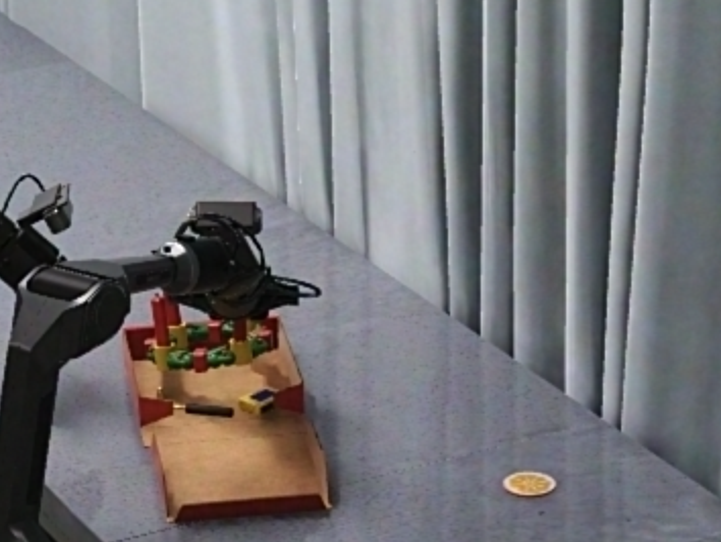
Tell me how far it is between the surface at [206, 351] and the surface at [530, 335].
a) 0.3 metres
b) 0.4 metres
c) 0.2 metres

b) 0.4 metres

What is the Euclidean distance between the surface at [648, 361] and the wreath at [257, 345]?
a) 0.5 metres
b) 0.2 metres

a) 0.5 metres

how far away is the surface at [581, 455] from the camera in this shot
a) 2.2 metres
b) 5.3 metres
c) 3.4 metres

c) 3.4 metres

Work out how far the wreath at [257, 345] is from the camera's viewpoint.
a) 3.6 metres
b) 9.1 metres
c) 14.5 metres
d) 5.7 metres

a) 3.6 metres

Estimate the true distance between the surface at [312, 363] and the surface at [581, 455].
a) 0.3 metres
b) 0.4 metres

b) 0.4 metres

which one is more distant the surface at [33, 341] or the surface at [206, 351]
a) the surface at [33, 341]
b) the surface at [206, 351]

b) the surface at [206, 351]

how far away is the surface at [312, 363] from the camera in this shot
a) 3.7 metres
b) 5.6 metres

a) 3.7 metres

